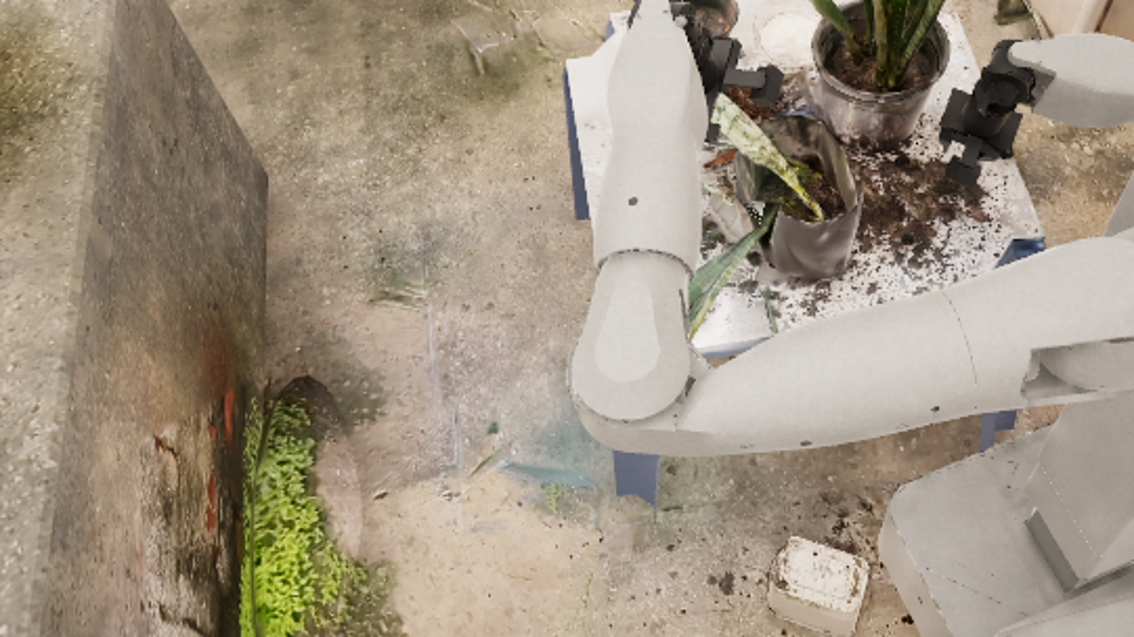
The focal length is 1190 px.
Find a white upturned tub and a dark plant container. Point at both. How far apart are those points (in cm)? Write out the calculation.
White upturned tub: pixel (793, 587), depth ≈ 198.5 cm
Dark plant container: pixel (810, 177), depth ≈ 178.8 cm
Gap in the image plane ≈ 67.4 cm
Depth gap = 198.5 − 178.8 = 19.7 cm
Straight-line distance = √(gap in the image plane² + depth gap²) = √(67.4² + 19.7²) = 70.2 cm
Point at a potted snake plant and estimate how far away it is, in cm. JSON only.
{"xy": [885, 86], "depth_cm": 180.2}
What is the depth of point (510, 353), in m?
2.38
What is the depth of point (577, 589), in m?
2.11
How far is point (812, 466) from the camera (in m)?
2.20
